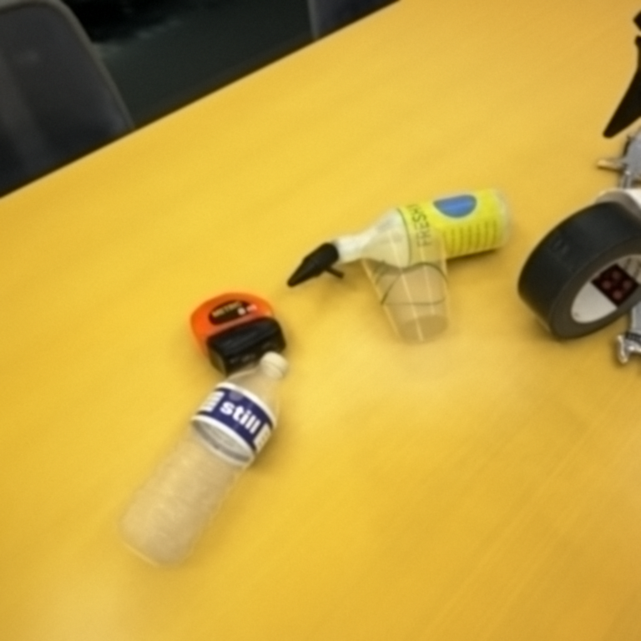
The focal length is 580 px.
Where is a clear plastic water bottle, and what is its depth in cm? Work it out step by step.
Location: (181, 520)
Edge pixels: (140, 556), (268, 362)
Span in the image = √((268 - 140)² + (556 - 362)²) = 232 px
Actual span ≈ 18.5 cm
Depth = focal length · actual span / span in the image = 580 · 18.5 / 232 = 46.2 cm
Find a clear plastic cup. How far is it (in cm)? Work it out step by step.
Location: (394, 258)
Edge pixels: (391, 226), (443, 333)
Span in the image = √((443 - 391)² + (333 - 226)²) = 119 px
Actual span ≈ 11.7 cm
Depth = focal length · actual span / span in the image = 580 · 11.7 / 119 = 57.0 cm
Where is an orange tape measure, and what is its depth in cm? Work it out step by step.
Location: (242, 338)
Edge pixels: (199, 350), (273, 313)
Span in the image = √((273 - 199)² + (350 - 313)²) = 83 px
Actual span ≈ 8.2 cm
Depth = focal length · actual span / span in the image = 580 · 8.2 / 83 = 57.3 cm
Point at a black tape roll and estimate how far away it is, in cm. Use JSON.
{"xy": [606, 248], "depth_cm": 47.6}
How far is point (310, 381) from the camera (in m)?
0.560
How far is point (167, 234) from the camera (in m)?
0.730
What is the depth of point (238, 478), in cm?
49.8
